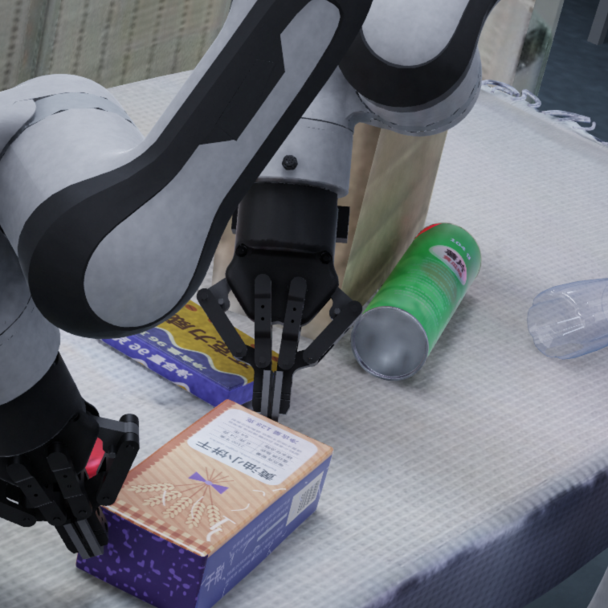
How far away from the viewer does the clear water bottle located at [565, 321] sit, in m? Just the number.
1.90

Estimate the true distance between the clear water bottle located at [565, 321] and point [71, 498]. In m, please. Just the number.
0.66

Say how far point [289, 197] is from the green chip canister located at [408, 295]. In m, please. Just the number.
0.24

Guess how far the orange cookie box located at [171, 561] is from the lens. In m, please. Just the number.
1.41

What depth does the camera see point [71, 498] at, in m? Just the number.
1.37

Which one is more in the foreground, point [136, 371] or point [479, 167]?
point [136, 371]

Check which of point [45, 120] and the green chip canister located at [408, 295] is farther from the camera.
green chip canister located at [408, 295]

